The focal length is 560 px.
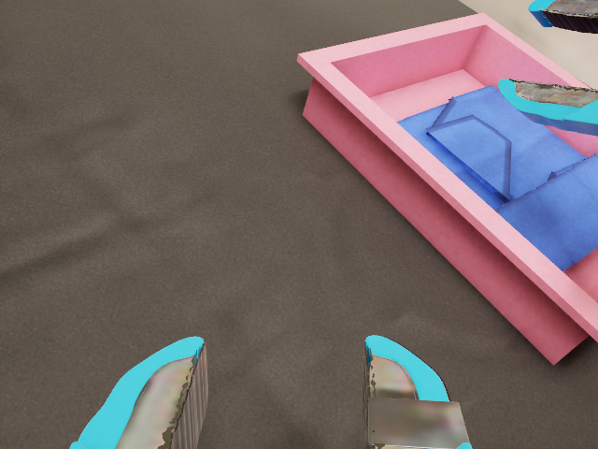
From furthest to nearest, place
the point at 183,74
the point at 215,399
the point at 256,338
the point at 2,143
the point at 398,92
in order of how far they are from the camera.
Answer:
1. the point at 398,92
2. the point at 183,74
3. the point at 2,143
4. the point at 256,338
5. the point at 215,399

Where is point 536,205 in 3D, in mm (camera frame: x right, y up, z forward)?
(220, 18, 519)

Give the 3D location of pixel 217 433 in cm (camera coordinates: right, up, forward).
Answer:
(-5.1, -12.9, 34.7)

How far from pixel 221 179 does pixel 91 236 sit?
0.407 ft

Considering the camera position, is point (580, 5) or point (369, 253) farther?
point (369, 253)

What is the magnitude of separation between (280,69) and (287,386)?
0.378 metres

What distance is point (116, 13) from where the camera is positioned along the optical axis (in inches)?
24.68

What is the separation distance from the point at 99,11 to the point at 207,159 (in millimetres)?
254

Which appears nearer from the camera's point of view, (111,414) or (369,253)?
(111,414)

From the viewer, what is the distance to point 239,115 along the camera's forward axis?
55.8 cm

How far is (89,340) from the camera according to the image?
36.7cm

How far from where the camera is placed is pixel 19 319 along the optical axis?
1.200ft

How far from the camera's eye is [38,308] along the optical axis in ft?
1.227

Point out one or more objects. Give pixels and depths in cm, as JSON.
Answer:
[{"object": "tub", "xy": [362, 107], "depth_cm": 49.6}]

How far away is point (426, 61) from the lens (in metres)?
0.645

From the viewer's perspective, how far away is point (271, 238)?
1.512 ft

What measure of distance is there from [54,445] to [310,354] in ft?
0.560

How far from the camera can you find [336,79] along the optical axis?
1.693 ft
